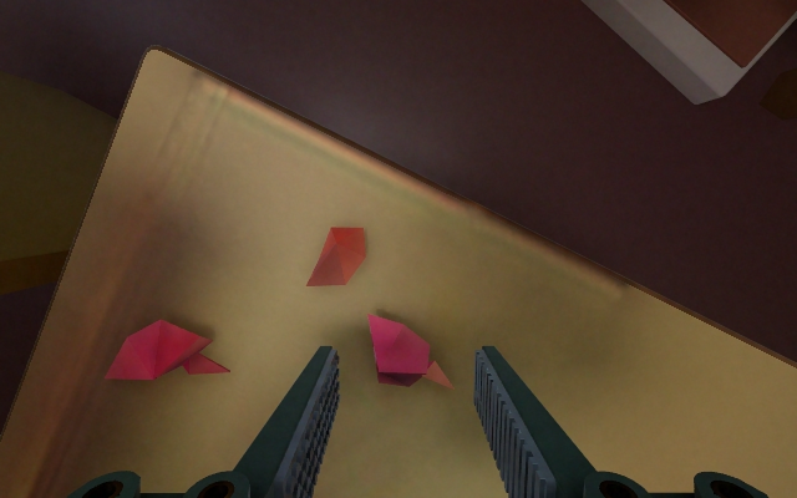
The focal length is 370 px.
Side offset from my fingertips to the spot at (599,453)? 9.5 centimetres right
Am I, at my fingertips, closer than 34 centimetres to the spot at (681,407)? yes
For the fingertips to meet the spot at (664,319), what sideways, vertical and forward/back shift is required? 12.0 centimetres right, 1.2 centimetres up, 3.0 centimetres forward
